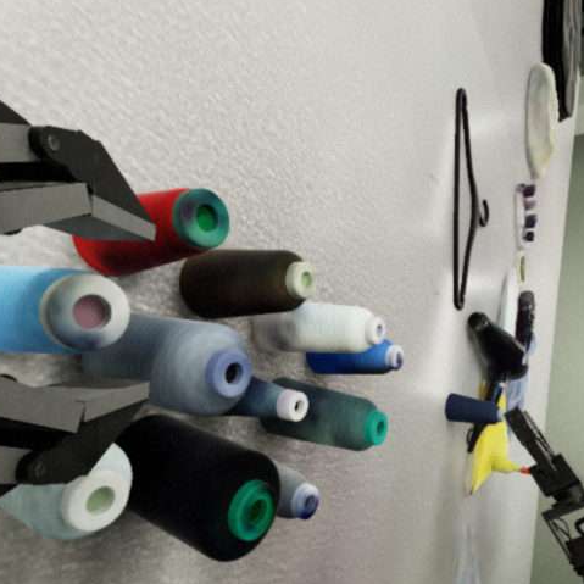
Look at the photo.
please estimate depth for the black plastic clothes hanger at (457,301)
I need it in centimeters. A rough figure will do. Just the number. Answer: 72
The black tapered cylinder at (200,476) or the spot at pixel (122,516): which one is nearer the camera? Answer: black tapered cylinder at (200,476)
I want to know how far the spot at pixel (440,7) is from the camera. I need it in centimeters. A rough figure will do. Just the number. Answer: 67
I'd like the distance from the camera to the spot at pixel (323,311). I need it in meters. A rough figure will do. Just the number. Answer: 0.31
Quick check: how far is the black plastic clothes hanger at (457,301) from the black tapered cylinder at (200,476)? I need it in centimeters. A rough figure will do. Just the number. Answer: 63
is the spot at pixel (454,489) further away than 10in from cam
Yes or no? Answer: yes
